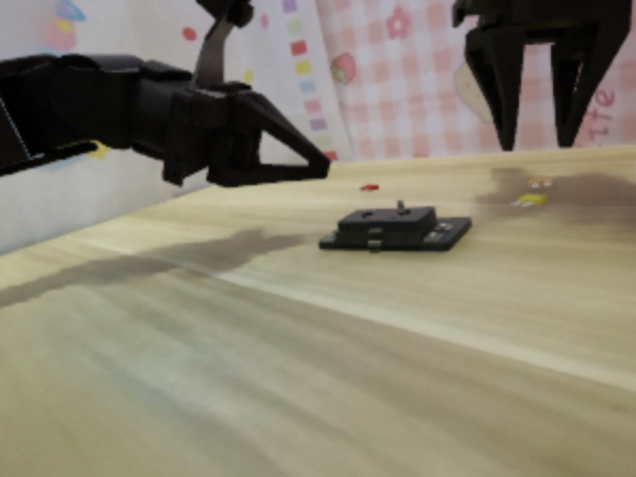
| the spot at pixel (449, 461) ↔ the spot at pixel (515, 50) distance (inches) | 9 |
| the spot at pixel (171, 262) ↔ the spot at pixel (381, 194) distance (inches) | 8 |
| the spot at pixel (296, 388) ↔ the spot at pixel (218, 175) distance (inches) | 8 |
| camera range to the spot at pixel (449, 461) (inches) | 5 |
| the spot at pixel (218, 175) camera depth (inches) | 14 |
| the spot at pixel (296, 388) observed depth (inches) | 7 |
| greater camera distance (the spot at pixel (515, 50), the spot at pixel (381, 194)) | spot at pixel (381, 194) |
